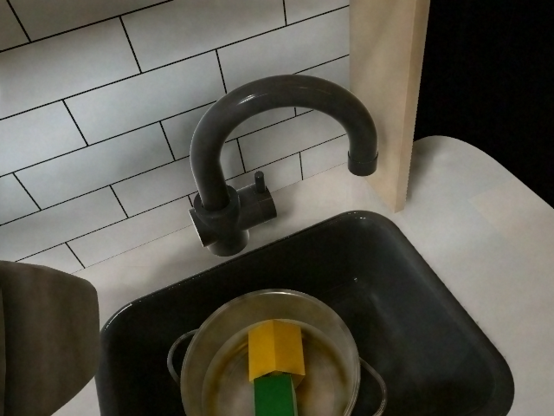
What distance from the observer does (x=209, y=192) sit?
328 millimetres

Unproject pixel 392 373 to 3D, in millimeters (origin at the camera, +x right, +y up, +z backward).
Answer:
(87, -124, -356)

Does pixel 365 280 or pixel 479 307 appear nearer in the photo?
pixel 479 307

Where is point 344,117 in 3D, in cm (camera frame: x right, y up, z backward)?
(4.2, 5.6, -29.3)

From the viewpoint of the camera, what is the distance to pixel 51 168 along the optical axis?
31.1 cm

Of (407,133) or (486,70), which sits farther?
(486,70)

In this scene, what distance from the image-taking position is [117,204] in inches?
13.88

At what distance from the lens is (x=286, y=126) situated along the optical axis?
36.8cm

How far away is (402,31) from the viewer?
0.886 feet

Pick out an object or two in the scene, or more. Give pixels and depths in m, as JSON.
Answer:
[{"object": "tap lever", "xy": [267, 205], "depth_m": 0.357}, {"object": "tap spout", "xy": [203, 151], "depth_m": 0.301}]

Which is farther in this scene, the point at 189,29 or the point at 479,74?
the point at 479,74

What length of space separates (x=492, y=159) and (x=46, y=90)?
13.63 inches

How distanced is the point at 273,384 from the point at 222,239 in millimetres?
109

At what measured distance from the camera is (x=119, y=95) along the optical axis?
29.6 centimetres

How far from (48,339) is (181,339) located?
0.693 feet

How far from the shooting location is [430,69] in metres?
1.396

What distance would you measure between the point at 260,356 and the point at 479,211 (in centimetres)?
20.3

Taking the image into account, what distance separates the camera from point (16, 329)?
139 mm
